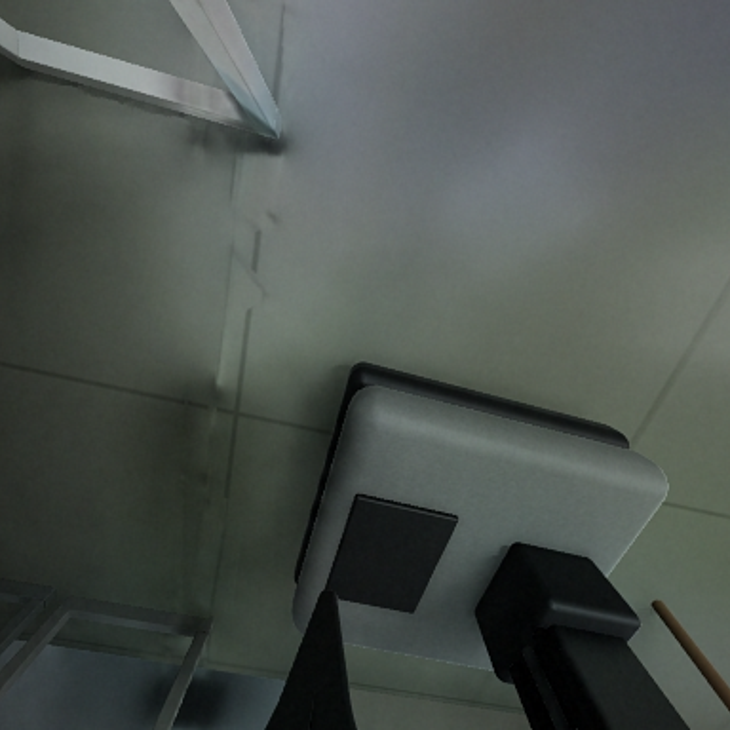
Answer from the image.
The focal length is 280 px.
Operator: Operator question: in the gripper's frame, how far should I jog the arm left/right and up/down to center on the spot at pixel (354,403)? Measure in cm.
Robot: 0.7 right; 6.4 down
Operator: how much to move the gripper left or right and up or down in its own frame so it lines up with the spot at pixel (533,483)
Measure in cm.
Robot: 24.7 right; 16.7 down
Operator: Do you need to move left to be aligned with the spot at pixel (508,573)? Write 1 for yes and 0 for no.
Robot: 0
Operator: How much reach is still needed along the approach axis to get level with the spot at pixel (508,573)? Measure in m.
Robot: 0.225
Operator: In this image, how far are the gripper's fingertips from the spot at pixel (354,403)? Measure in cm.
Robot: 28.6
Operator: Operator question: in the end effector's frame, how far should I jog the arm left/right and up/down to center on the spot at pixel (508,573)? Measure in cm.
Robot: 22.5 right; 30.2 down
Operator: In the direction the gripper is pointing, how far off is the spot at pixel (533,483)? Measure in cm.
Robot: 24.7
